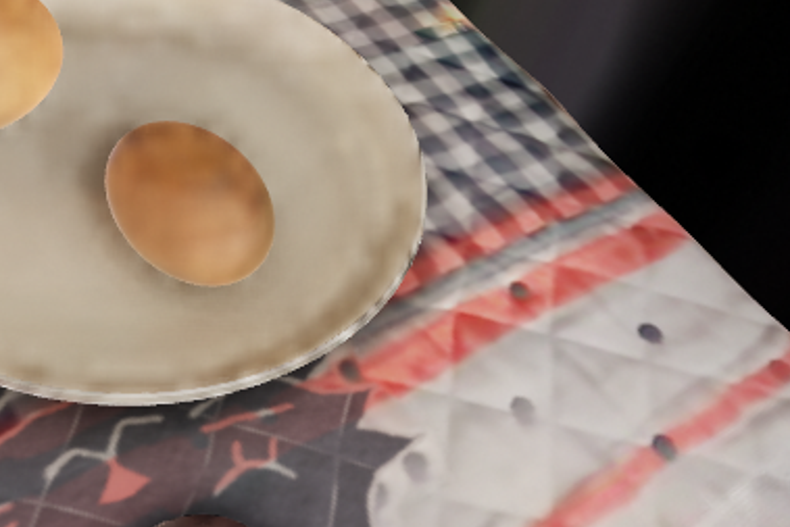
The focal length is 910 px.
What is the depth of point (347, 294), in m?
0.288
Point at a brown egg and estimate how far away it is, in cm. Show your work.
Pixel: (176, 198)
Endpoints: (123, 136), (256, 269)
Apparent size = sqrt((256 - 123)^2 + (269 - 136)^2) = 188 px
Actual size ≈ 5.6 cm
Depth = focal length * actual size / apparent size = 910 * 5.6 / 188 = 27.1 cm
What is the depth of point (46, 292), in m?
0.272
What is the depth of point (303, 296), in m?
0.290
